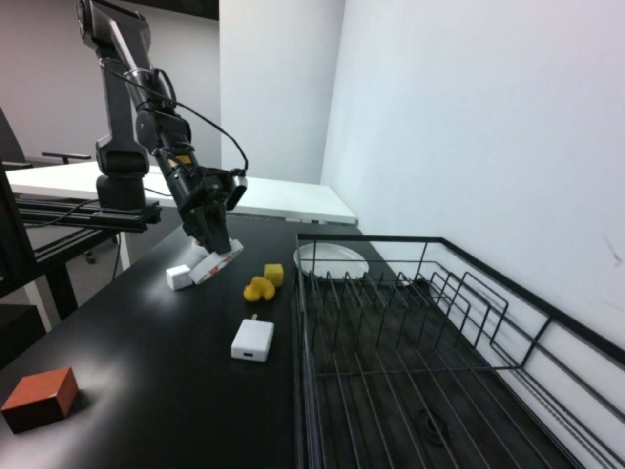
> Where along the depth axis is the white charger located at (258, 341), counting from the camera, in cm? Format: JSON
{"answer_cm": 31.2}
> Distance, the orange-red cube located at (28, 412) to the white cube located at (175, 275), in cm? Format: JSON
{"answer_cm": 22.1}
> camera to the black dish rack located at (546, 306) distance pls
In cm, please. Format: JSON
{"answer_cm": 27.4}
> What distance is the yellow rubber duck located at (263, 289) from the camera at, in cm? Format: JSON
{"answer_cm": 41.2}
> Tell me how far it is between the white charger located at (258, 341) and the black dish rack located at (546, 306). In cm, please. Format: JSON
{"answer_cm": 35.9}
